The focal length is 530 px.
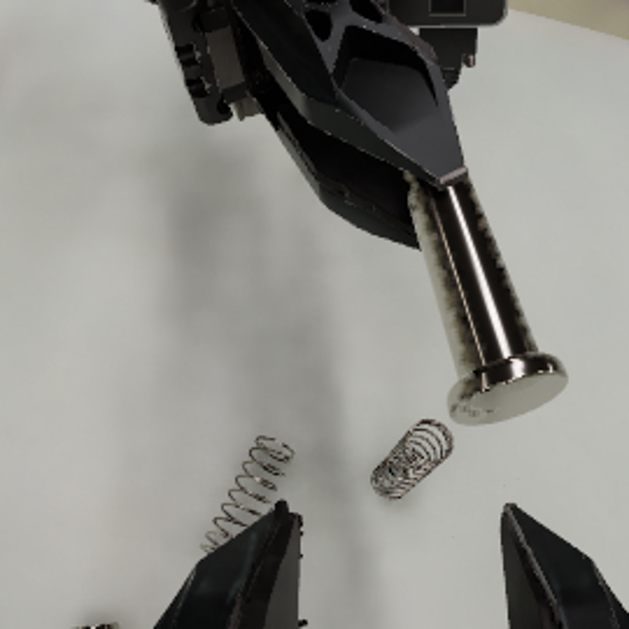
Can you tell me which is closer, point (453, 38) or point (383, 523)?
point (453, 38)

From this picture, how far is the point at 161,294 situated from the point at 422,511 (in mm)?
145

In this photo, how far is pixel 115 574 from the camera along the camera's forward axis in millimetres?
173

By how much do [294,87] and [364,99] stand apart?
1.4 centimetres

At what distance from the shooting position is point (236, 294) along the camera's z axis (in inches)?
9.83

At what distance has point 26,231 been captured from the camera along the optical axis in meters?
0.243

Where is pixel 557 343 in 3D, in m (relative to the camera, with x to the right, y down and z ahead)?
(0.125, 0.021, 0.263)

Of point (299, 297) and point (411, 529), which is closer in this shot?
point (411, 529)

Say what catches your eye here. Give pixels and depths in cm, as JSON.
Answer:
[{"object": "metal coil spring", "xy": [401, 446], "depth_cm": 17.5}, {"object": "metal pin", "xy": [497, 338], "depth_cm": 6.8}]

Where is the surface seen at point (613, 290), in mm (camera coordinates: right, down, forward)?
(179, -6, 291)

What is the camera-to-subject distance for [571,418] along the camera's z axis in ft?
0.781

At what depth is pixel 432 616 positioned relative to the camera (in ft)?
0.596

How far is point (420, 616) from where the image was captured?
18.1cm

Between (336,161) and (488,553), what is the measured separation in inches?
6.77

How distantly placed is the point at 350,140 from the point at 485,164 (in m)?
0.283

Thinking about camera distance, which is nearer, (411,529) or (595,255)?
(411,529)

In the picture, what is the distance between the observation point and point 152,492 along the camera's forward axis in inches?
7.61

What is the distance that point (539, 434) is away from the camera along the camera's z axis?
0.232m
